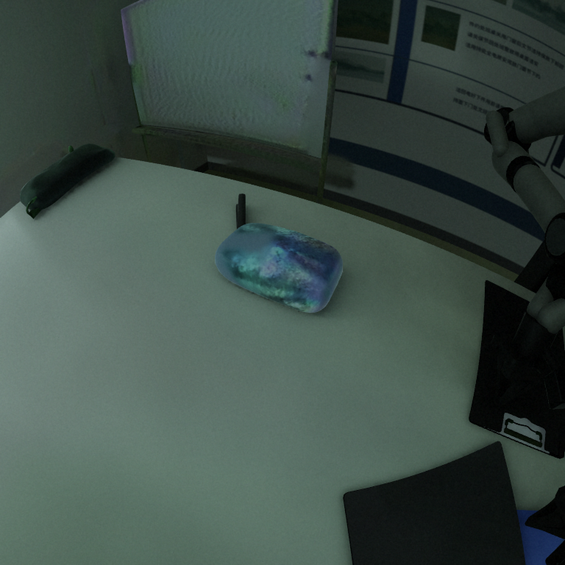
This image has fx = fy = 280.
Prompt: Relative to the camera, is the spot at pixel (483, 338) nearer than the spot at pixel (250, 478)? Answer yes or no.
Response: no

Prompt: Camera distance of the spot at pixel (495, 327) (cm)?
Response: It's about 40.2 cm away.

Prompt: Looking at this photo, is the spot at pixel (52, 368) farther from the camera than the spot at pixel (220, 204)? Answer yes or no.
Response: no

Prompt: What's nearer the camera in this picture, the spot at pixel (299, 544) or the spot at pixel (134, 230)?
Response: The nearer one is the spot at pixel (299, 544).

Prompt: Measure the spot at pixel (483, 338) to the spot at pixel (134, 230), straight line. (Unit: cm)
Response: The distance is about 72.6 cm.

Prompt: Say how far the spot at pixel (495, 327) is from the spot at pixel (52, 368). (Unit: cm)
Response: approx 76.9 cm

